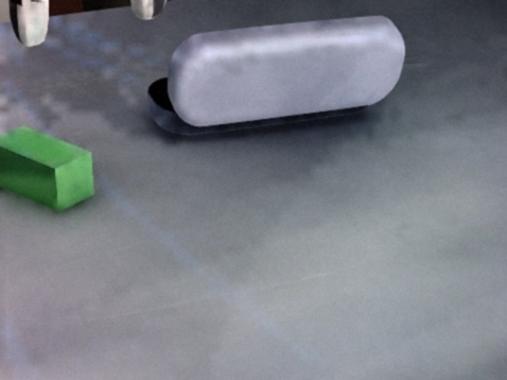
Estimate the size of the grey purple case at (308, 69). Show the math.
Real size ≈ 18.4 cm
Opposite edges: (147, 90), (403, 58)
Size in pixels = √((403 - 147)² + (90 - 58)²) = 258 px
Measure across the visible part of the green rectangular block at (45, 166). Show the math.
Real size ≈ 4.0 cm
Opposite edges: (33, 200), (56, 139)
Size in pixels = √((56 - 33)² + (200 - 139)²) = 65 px
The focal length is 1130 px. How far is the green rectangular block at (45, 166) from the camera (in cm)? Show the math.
Distance = focal length · real size / size in pixels = 1130 · 4.0 / 65 = 69.5 cm
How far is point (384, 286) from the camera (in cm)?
61.6
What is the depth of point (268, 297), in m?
0.600
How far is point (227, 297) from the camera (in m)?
0.598
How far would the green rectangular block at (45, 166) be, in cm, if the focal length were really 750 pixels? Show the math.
Distance = focal length · real size / size in pixels = 750 · 4.0 / 65 = 46.2 cm
